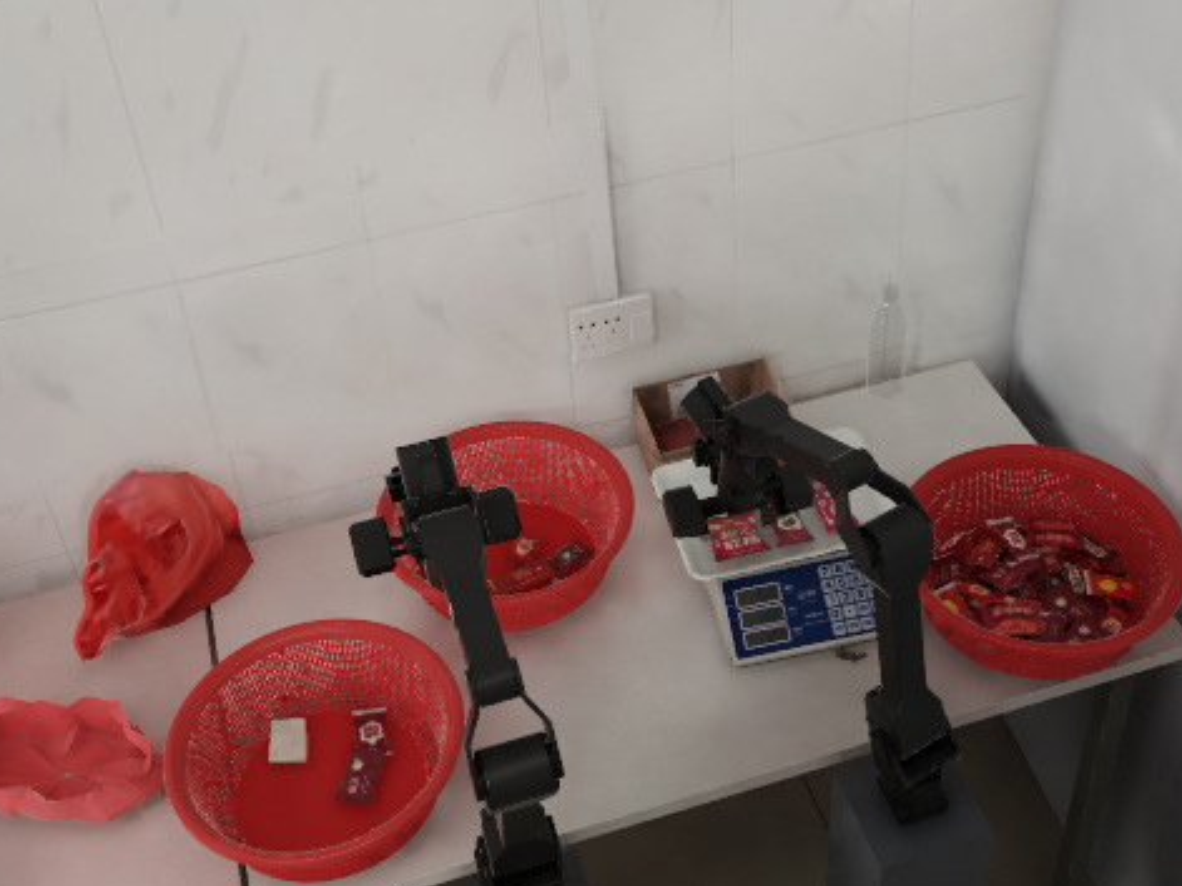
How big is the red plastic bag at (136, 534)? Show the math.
Actual span ≈ 21.1 cm
Edge pixels: (114, 481), (175, 624)
Apparent span = √((175 − 114)² + (624 − 481)²) = 155 px
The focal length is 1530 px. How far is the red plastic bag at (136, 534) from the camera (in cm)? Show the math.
Depth = focal length × actual span / apparent span = 1530 × 21.1 / 155 = 208.3 cm
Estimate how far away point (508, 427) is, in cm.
216.9
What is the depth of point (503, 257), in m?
2.041
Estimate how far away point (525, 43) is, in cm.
186.1
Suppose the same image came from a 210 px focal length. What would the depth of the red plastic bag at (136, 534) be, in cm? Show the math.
Depth = focal length × actual span / apparent span = 210 × 21.1 / 155 = 28.6 cm
